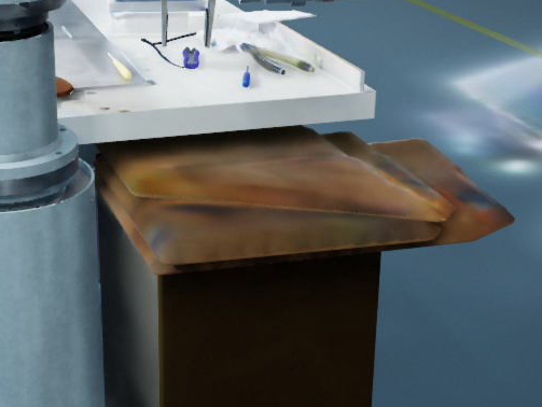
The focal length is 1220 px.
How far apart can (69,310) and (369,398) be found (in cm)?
77.9

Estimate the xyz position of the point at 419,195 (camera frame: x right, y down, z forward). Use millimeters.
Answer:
(200, -11, 1640)

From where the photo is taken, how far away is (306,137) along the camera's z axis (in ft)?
5.851

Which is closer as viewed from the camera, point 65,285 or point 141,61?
point 65,285

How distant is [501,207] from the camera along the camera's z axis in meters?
1.670

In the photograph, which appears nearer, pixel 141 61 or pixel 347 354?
pixel 347 354

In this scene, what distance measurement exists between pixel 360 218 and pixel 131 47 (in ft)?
1.853

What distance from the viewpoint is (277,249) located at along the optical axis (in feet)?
4.940

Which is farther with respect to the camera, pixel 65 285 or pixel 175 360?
pixel 175 360

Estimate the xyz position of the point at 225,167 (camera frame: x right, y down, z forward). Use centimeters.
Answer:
(-6.2, -4.9, 166.0)

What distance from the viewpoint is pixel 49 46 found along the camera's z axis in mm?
1038

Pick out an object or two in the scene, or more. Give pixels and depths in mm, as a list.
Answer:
- white paper [248,17]: 1993 mm
- brown block [158,224]: 1535 mm
- pliers [262,55]: 1868 mm

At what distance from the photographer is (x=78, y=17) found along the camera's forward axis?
2.083 meters

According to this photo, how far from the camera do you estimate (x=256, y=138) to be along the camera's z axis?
5.813 feet

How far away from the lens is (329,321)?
1698 mm

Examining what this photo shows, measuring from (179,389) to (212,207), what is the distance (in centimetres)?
26.1

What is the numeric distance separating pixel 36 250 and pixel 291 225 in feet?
1.771

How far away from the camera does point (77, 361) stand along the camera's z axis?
3.667 ft
